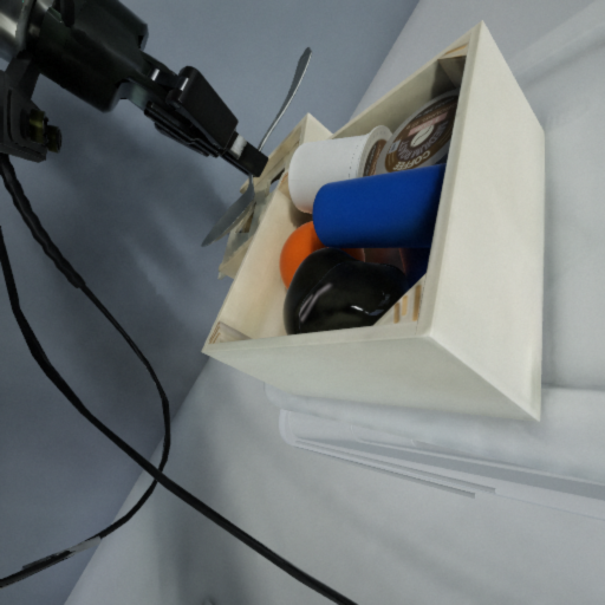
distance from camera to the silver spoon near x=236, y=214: 35 cm.
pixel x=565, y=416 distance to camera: 10 cm.
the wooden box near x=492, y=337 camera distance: 9 cm.
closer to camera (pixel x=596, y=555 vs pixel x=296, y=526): Pixel x=596, y=555.
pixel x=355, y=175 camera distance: 16 cm.
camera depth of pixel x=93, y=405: 63 cm.
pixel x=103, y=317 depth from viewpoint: 58 cm.
